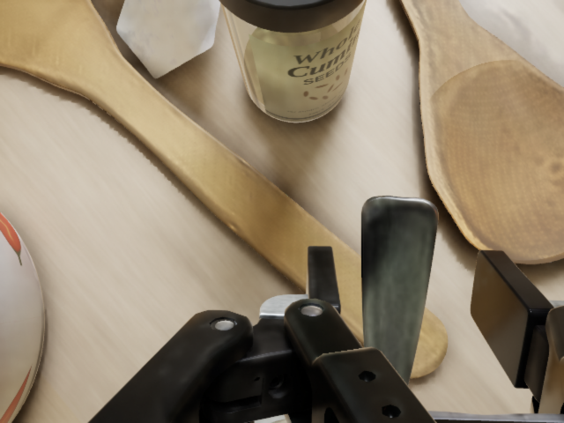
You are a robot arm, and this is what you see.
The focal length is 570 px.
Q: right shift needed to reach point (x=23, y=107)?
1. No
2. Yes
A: 1
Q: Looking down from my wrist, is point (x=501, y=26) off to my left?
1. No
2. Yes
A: 1
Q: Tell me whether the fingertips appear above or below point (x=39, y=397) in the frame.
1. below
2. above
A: 2
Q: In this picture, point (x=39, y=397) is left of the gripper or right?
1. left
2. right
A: 1
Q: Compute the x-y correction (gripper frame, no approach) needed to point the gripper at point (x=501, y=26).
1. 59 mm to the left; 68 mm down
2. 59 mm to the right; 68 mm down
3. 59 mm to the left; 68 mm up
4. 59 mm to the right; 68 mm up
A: 4
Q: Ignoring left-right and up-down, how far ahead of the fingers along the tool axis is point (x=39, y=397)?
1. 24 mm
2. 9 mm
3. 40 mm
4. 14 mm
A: 3
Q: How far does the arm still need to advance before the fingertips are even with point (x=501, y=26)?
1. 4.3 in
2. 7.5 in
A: 1
